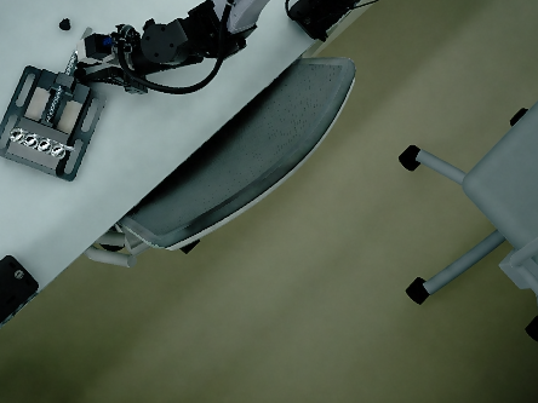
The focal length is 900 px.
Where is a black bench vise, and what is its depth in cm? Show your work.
Position in the image: (59, 84)
Opposite edges: (14, 92), (95, 125)
Size in the image = sqrt((95 - 14)^2 + (125 - 92)^2) = 87 px
True size ≈ 13.4 cm
Distance = focal length * true size / size in the image = 900 * 13.4 / 87 = 138.6 cm
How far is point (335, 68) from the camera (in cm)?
142.5
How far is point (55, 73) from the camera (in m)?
1.435
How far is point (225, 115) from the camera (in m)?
1.488
